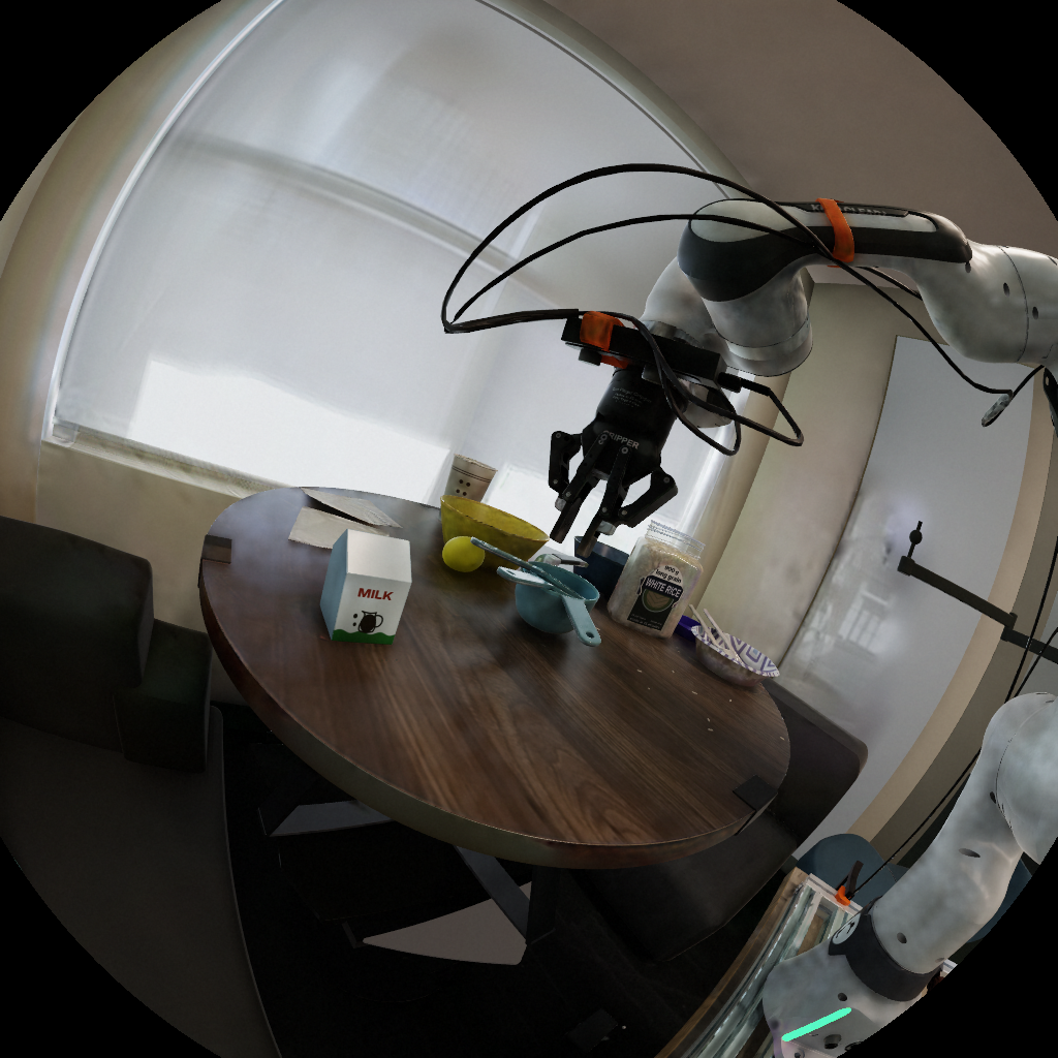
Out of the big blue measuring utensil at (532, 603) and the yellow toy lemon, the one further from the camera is the yellow toy lemon.
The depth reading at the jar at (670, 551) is 56.1 centimeters.
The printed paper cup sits 73.1 centimeters from the camera.
